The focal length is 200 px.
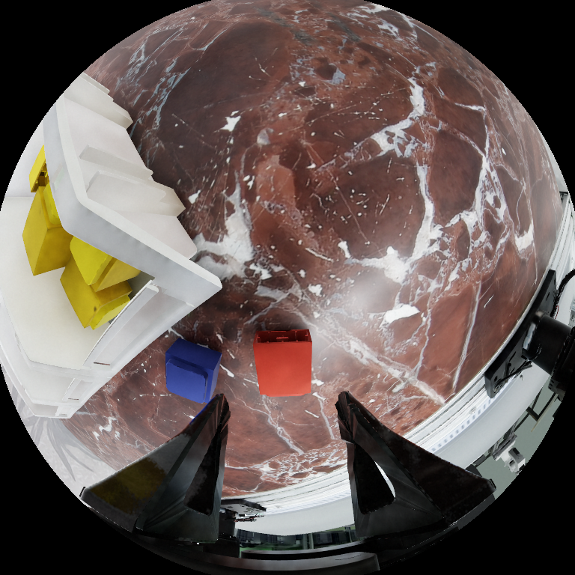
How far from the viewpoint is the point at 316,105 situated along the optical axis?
0.09 meters

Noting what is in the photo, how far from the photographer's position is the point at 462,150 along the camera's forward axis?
0.291ft

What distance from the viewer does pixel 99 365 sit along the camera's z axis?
8.5 cm

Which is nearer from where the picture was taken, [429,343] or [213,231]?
[213,231]

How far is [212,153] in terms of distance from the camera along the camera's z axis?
0.307ft

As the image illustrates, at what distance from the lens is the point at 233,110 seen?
0.283ft

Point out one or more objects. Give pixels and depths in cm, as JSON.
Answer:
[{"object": "blue toy brick", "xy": [184, 361], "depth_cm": 10.5}, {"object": "red toy brick", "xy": [281, 376], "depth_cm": 11.2}]

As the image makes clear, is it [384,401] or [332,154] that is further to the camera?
[384,401]

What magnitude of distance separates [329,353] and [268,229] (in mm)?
85

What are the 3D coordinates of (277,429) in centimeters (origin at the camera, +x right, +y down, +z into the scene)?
(-0.9, 12.2, 14.7)

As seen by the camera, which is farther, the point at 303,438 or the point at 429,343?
the point at 303,438

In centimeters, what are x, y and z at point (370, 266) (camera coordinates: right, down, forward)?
(4.9, -1.2, 11.2)

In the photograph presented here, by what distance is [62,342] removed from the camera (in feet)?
0.22

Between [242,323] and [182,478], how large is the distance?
9.2cm

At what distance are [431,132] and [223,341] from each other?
20.3cm

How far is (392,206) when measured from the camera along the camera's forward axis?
0.10 meters

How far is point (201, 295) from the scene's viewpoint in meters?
0.08

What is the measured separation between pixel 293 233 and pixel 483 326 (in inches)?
7.59
